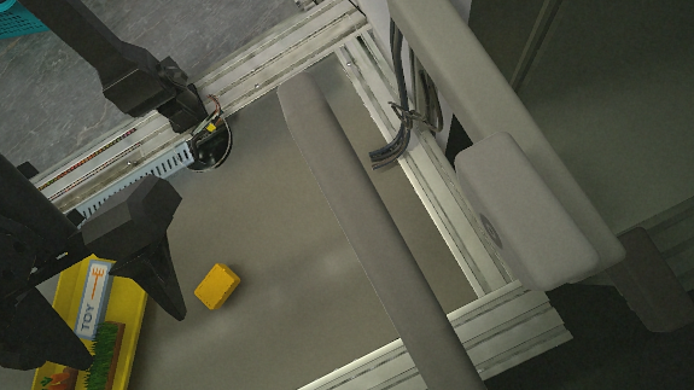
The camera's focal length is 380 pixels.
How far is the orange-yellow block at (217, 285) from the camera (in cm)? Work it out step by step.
True span ≈ 6.0 cm
Endpoints: (204, 303), (230, 269)
Apparent span = √((230 − 204)² + (303 − 269)²) = 43 px
Depth = focal length × true span / apparent span = 380 × 6.0 / 43 = 53.0 cm
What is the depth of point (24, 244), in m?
0.20
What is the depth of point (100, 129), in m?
0.68
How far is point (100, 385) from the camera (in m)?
0.56
